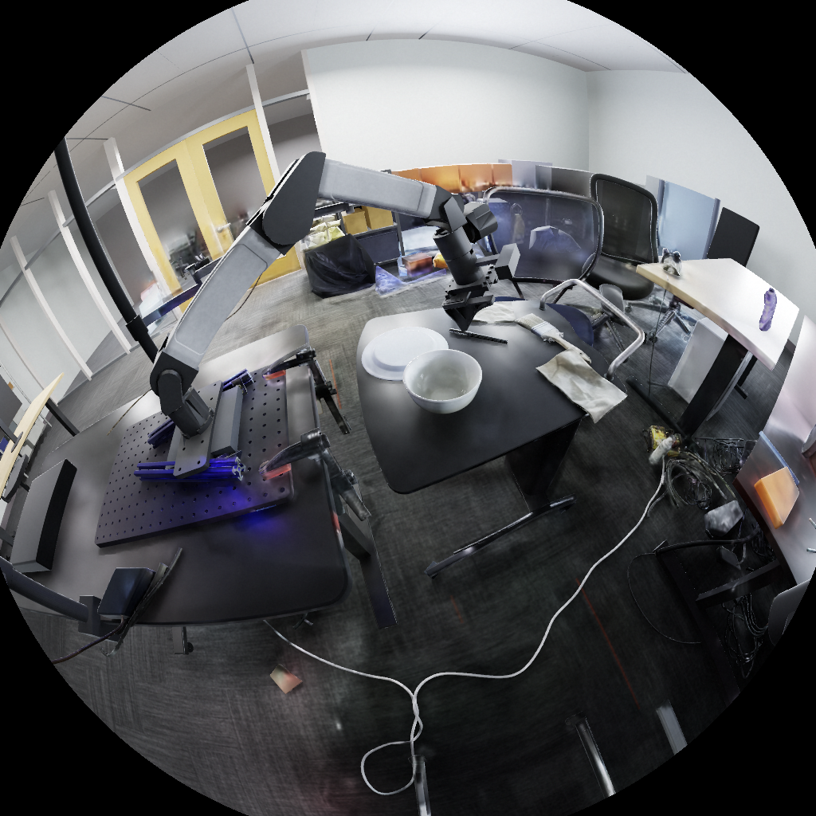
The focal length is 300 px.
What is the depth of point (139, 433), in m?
0.473
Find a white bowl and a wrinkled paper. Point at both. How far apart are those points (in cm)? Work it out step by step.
White bowl: pixel (430, 382), depth ≈ 55.5 cm
Wrinkled paper: pixel (603, 400), depth ≈ 45.6 cm
Offset in the image plane ≈ 30.5 cm
Depth offset = 55.5 − 45.6 = 9.9 cm
Total distance = √(offset in the image plane² + depth offset²) = √(30.5² + 9.9²) = 32.1 cm
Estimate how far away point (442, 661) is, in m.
0.726
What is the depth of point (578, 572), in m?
0.844
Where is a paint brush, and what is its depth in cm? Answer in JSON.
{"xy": [541, 332], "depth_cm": 62.3}
